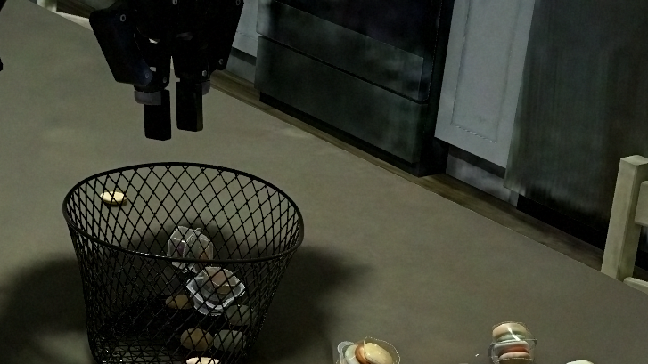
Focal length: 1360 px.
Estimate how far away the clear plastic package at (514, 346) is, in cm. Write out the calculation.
True span ≈ 3.2 cm
Edges: (490, 344), (534, 348)
Apparent span = sqrt((534 - 490)^2 + (348 - 344)^2) = 44 px
Distance = focal length * true span / apparent span = 1360 * 3.2 / 44 = 98.9 cm
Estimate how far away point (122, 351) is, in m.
0.995
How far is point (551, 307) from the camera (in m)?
1.119
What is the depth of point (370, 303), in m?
1.102
